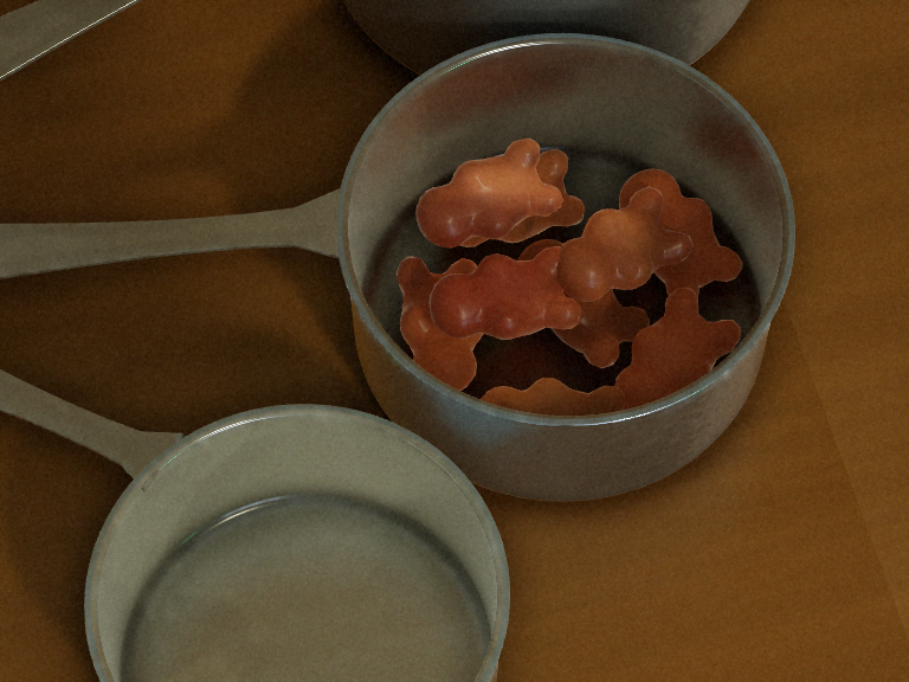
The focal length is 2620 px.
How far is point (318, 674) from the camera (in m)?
0.40
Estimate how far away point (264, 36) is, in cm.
46.1
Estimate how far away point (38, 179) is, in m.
0.45
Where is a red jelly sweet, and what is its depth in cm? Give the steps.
Position in the image: (642, 238)
Edges: (596, 212), (639, 286)
Apparent size = √((639 − 596)² + (286 − 212)²) = 86 px
Physical size ≈ 1.4 cm
Distance = focal length × physical size ÷ apparent size = 2620 × 1.4 ÷ 86 = 42.7 cm
